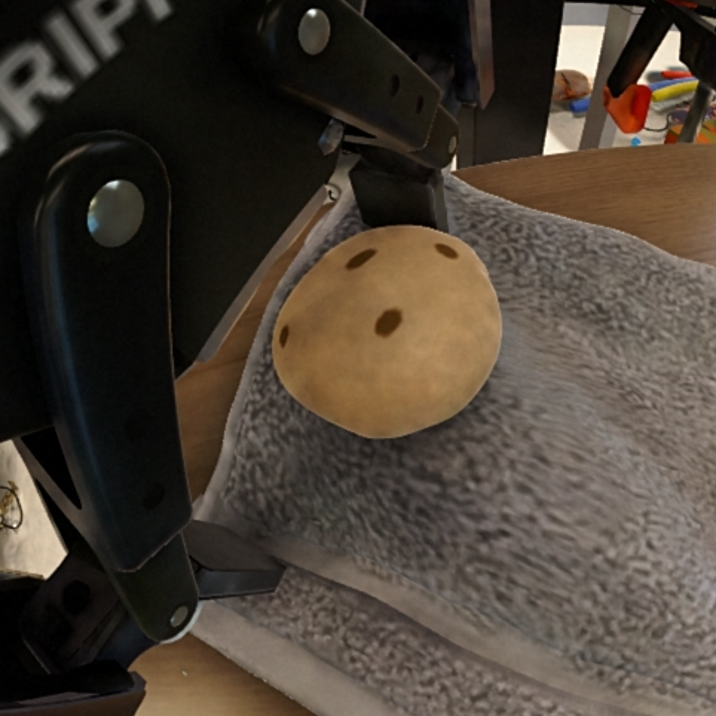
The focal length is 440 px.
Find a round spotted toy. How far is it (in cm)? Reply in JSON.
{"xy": [361, 323], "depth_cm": 7.3}
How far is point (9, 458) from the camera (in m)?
0.92
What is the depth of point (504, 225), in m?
0.12
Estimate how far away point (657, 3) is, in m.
0.21
